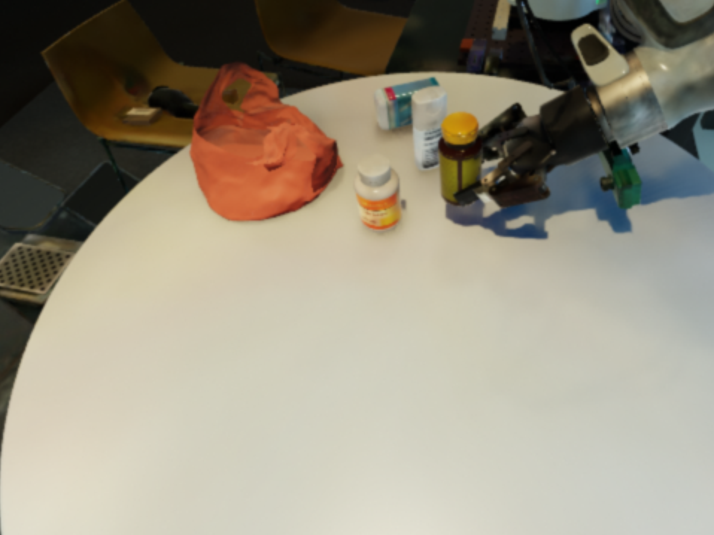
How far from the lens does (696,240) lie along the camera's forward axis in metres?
0.56

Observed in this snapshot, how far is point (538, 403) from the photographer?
1.588 ft

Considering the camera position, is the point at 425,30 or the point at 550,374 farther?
the point at 425,30

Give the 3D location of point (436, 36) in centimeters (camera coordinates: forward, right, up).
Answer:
(98.3, 16.7, 48.3)

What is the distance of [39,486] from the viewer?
0.51 m

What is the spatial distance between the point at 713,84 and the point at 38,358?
762 millimetres

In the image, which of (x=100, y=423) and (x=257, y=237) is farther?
(x=257, y=237)

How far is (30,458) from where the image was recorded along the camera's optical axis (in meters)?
0.53

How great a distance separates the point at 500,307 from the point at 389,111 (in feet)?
1.14

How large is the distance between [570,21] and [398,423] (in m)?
0.84

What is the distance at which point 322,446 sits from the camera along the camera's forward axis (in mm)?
493

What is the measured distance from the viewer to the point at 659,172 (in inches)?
24.88

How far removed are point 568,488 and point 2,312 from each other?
1.96 metres

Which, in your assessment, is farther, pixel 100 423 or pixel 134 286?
pixel 134 286

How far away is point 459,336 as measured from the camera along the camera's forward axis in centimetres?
53.8

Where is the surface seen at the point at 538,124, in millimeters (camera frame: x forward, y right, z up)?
(525, 206, 161)

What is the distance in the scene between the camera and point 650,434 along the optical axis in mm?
451

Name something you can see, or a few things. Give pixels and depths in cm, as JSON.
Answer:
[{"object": "orange plastic bag", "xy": [258, 182], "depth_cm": 65.1}, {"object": "yellow seat", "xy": [333, 30], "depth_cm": 167.7}]
